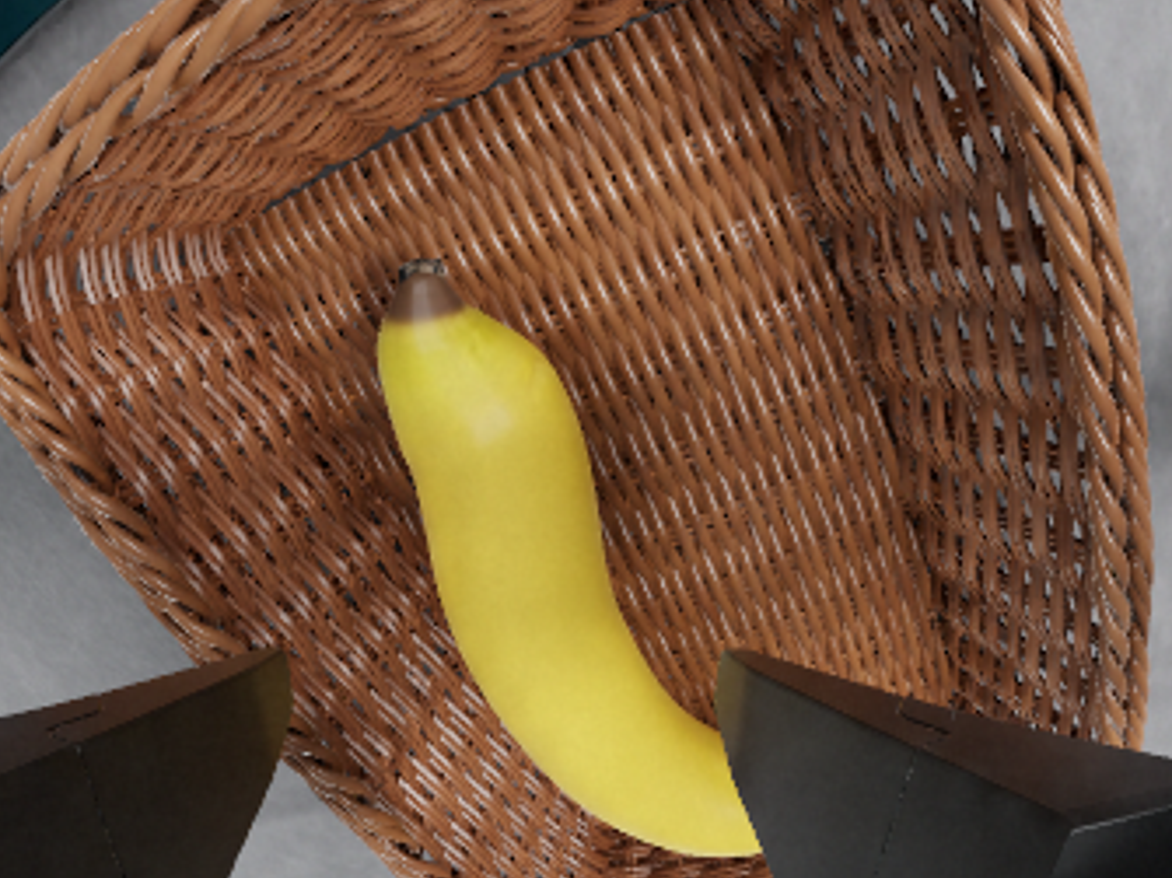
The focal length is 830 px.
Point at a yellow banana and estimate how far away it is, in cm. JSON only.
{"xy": [453, 432], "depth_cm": 15.2}
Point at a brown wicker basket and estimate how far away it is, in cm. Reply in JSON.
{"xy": [764, 365], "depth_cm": 17.9}
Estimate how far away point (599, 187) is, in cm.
16.1
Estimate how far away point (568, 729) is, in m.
0.186
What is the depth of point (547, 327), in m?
0.176
